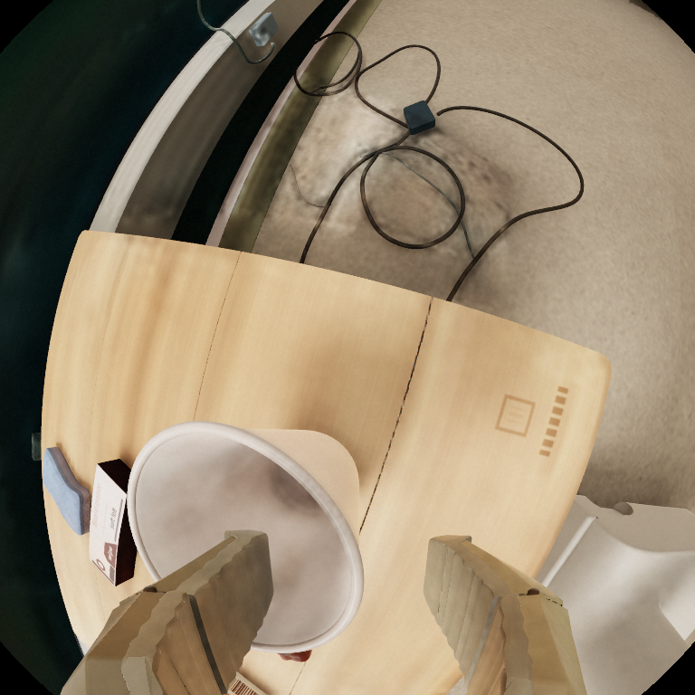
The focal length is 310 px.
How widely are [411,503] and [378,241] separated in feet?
1.98

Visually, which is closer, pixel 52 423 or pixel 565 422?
pixel 565 422

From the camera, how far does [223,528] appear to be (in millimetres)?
147

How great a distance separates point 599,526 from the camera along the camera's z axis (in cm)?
35.1

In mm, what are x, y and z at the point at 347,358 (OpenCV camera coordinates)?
(0, 8, 213)

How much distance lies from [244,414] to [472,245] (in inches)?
24.33

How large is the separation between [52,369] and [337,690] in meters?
0.52

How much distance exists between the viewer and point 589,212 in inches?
23.03

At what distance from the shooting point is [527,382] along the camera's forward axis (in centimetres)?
18.7

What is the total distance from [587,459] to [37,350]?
2.482 ft

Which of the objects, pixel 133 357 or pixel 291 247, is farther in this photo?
pixel 291 247

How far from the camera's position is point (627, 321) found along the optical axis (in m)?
0.55

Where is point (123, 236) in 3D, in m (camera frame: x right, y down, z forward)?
(-0.254, -0.126, 0.277)

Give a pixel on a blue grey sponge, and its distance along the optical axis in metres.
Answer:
(56, 467), 0.252 metres

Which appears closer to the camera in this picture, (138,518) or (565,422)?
(138,518)

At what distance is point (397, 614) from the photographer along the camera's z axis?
186 mm

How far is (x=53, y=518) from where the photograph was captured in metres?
0.28

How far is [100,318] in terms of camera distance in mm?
272
